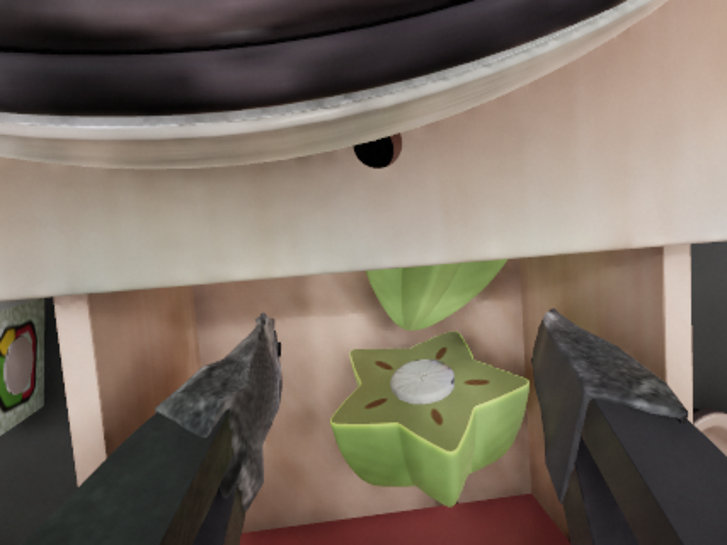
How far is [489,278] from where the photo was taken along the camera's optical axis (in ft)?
0.544

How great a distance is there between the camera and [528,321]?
187 millimetres

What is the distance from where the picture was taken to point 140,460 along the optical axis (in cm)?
8.2

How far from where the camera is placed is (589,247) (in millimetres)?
95

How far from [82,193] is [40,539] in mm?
46

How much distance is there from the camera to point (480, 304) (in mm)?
191

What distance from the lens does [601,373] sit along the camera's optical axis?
3.63 inches

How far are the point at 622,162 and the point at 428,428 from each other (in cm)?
8.3

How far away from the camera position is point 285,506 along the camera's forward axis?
19.2cm

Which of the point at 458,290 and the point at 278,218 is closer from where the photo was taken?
the point at 278,218

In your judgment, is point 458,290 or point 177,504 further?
point 458,290

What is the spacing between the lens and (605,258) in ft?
0.437

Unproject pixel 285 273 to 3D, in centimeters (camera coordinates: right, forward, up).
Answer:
(-1.2, 9.1, 0.0)

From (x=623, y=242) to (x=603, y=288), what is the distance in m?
0.043

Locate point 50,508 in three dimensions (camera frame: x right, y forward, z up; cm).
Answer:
(-10.4, 20.2, -7.8)

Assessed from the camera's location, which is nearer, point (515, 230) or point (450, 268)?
point (515, 230)

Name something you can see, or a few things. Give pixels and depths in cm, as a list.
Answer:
- green toy [450,424]: 14.9 cm

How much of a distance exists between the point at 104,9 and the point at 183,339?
5.96 inches
